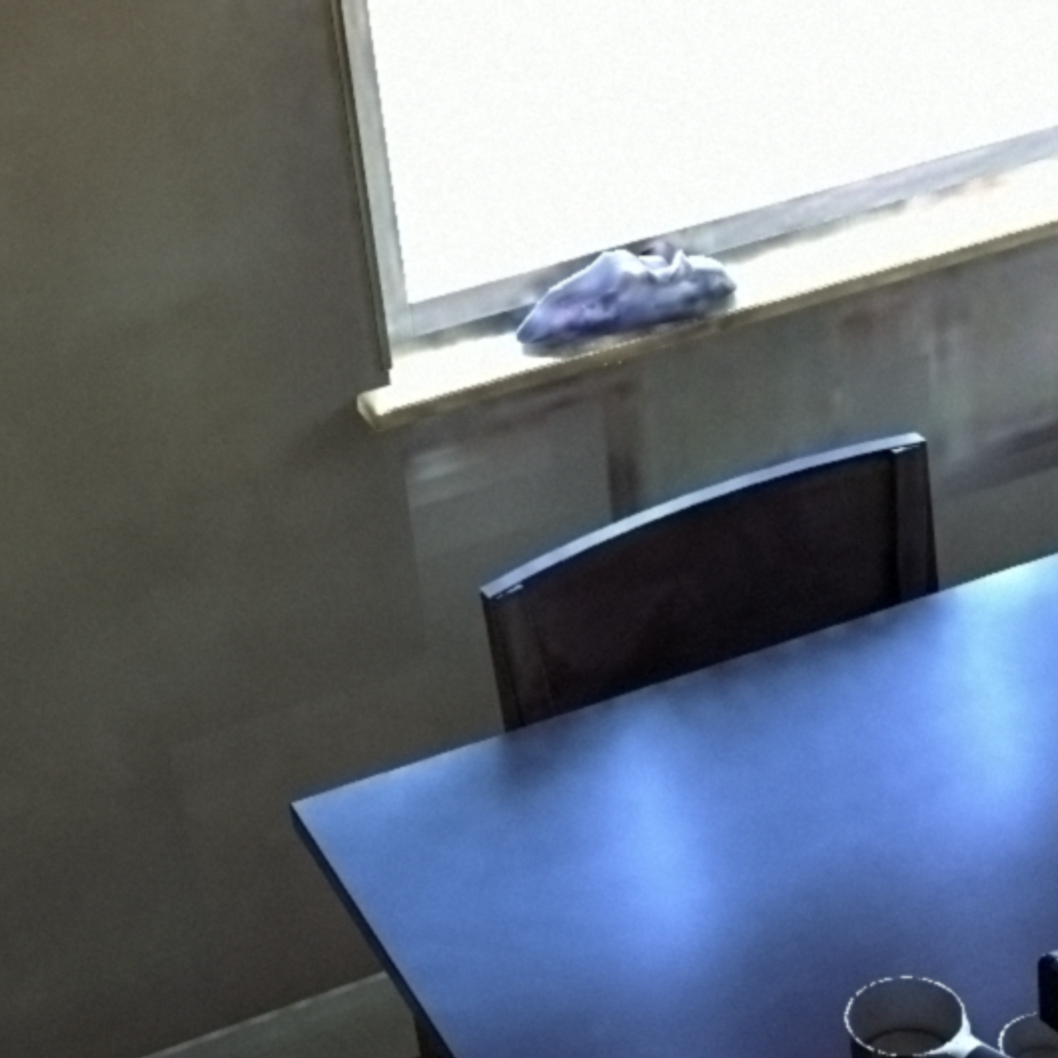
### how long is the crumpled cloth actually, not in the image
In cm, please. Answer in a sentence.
End to end, the crumpled cloth spans about 20 centimetres.

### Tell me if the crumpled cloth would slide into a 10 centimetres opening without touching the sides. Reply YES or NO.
YES

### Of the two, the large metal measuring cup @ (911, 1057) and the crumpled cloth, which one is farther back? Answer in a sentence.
Between the large metal measuring cup @ (911, 1057) and the crumpled cloth, the one lying at greater depth is the crumpled cloth.

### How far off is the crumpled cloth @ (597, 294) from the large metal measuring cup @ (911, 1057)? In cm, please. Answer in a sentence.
The estimated distance from the crumpled cloth @ (597, 294) to the large metal measuring cup @ (911, 1057) is 108 centimetres.

